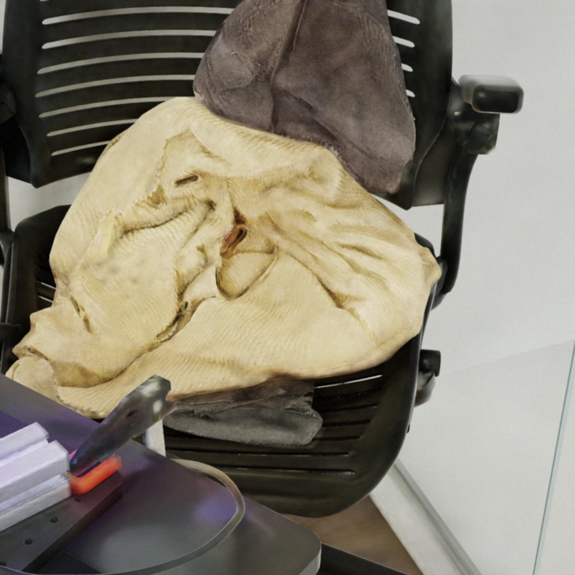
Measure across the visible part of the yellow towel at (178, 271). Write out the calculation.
Physical size ≈ 39.2 cm
Edges: (59, 226), (394, 353)
Apparent size = √((394 - 59)² + (353 - 226)²) = 358 px
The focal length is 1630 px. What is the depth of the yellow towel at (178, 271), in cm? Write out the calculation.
Distance = focal length · physical size / apparent size = 1630 · 39.2 / 358 = 178.5 cm
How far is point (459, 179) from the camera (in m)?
1.739
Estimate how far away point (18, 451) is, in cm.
109.1
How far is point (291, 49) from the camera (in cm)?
169.9
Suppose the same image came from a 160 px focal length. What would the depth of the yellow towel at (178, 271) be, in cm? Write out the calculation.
Distance = focal length · physical size / apparent size = 160 · 39.2 / 358 = 17.5 cm
